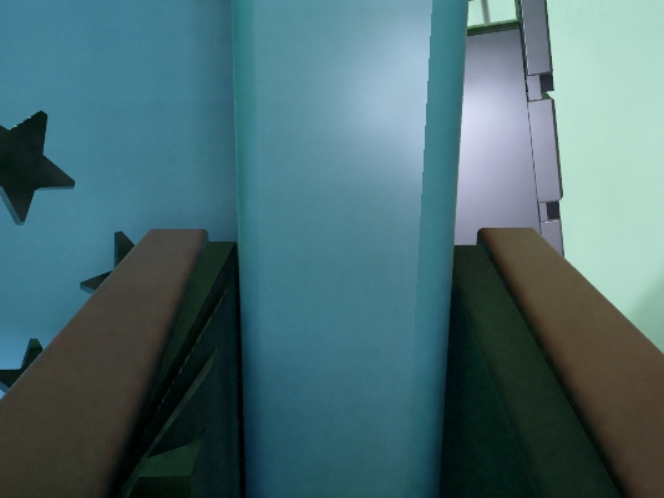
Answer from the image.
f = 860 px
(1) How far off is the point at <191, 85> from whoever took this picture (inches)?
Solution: 3.2 inches.
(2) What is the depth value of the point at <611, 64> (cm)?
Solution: 64.1 centimetres.
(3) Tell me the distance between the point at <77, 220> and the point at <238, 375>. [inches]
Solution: 1.3 inches.
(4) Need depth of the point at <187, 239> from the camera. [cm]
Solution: 5.9 centimetres.
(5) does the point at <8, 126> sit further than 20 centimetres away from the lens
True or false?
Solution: False.
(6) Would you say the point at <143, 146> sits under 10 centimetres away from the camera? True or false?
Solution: True.
